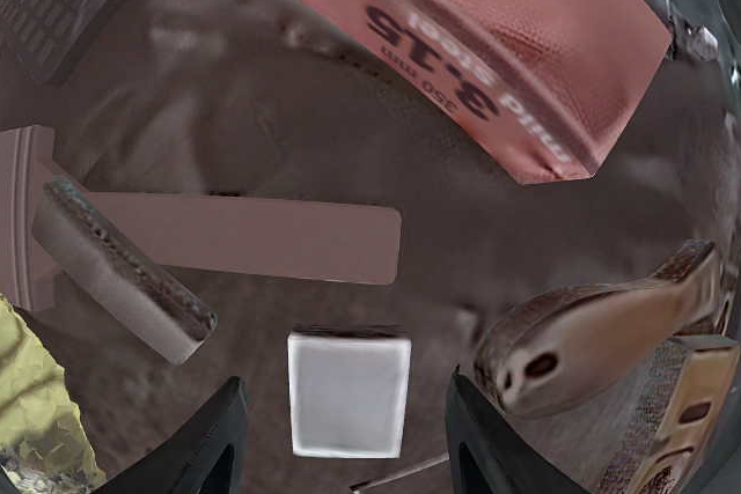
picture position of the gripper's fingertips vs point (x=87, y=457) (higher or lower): higher
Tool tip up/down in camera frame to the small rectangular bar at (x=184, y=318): up
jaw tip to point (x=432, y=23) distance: 0.098 m
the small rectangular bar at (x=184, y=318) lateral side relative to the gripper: left
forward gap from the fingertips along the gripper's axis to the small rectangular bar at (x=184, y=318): 0.007 m
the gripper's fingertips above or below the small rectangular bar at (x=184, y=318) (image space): below
